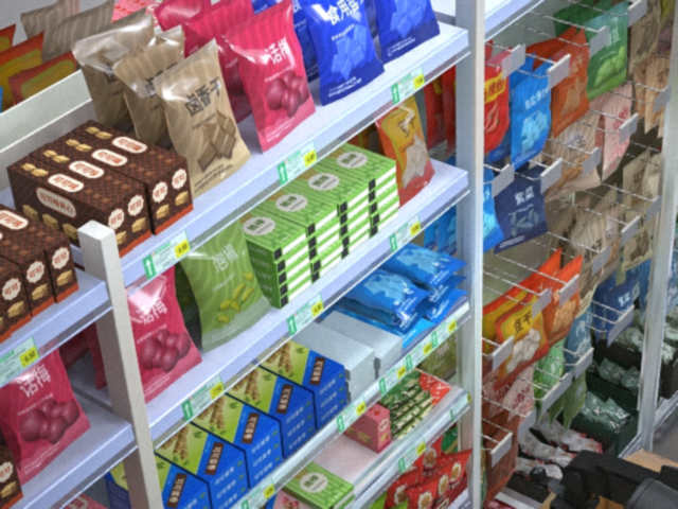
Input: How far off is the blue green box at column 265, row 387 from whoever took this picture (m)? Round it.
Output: ~2.5 m
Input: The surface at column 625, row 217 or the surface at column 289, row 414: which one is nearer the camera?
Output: the surface at column 289, row 414
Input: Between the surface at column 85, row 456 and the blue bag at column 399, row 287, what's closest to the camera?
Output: the surface at column 85, row 456
